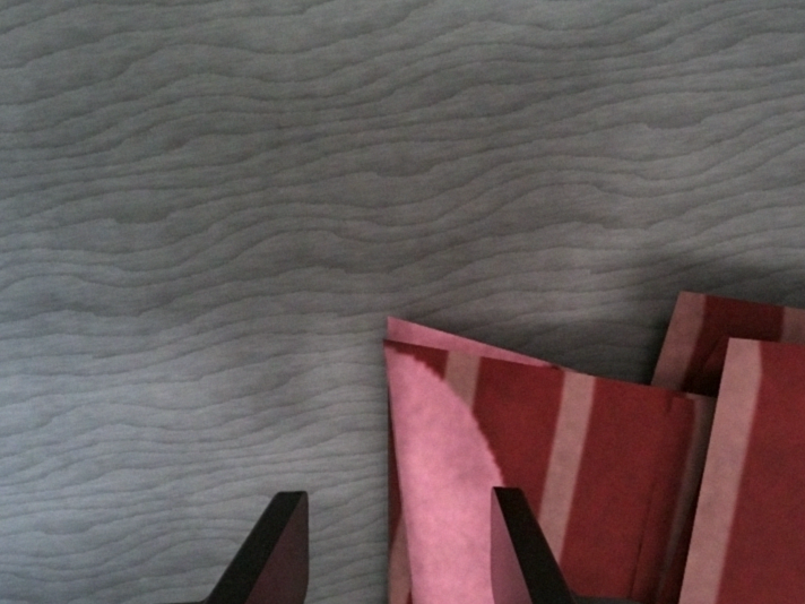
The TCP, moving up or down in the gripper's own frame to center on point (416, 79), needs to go 0.097m up.
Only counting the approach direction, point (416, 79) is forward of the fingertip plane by 0.013m.
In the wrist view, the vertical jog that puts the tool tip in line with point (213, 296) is 0.047m up.
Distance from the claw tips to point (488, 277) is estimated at 0.060m.
